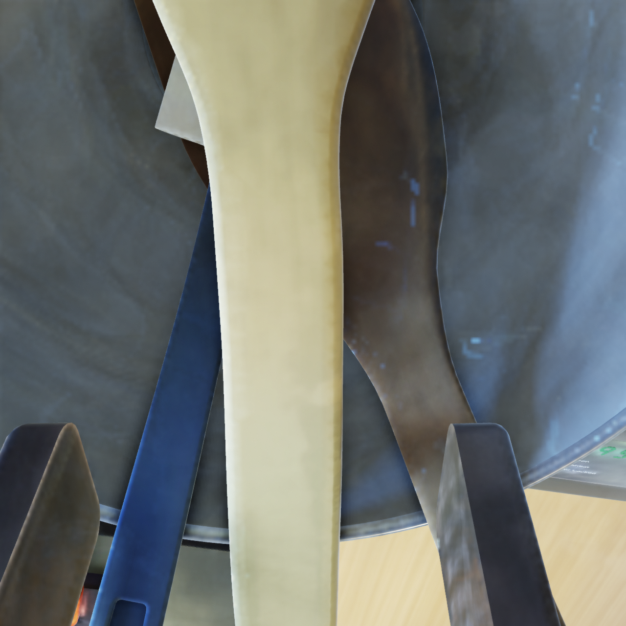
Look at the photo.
Is the wooden spoon located at (301,68) nearer than 5 cm to the camera or not? Yes or no?
no
depth check: pixel (500,30) beyond pixel (84,476)? Yes or no?
yes
How much distance separates the camera from pixel (18,83)?
19.1 cm
Give the 3D distance separating pixel (321,340) and the wooden spoon located at (301,68).
5.0 cm
